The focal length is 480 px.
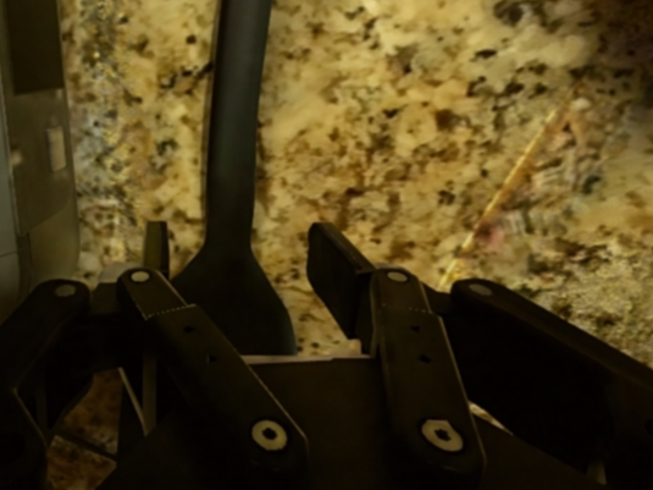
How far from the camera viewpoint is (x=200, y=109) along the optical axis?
0.228 metres

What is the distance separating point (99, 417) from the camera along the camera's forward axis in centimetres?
28.4

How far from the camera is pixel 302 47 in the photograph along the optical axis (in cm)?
22.9

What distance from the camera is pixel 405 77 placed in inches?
9.72

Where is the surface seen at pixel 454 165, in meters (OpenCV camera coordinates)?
(0.056, -0.043, 0.271)

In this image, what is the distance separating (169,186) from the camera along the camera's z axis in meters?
0.239

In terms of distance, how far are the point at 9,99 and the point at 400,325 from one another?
0.497 feet

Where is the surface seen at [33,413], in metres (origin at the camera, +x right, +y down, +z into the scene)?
(-0.058, 0.033, 0.088)

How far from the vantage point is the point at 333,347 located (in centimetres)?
29.8

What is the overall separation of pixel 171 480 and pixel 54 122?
0.169m

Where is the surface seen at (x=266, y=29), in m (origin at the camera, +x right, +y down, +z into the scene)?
(-0.029, -0.098, 0.208)

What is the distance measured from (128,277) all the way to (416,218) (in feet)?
0.622

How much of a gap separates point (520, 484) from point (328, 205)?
18.6 centimetres

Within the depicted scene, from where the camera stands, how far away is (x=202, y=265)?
0.253 metres

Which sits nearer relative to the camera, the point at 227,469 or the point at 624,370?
the point at 227,469

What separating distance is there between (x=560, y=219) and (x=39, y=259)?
258 mm

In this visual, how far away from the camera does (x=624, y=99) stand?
277 millimetres

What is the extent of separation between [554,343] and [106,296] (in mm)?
98

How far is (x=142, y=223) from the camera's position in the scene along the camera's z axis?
24.3 centimetres
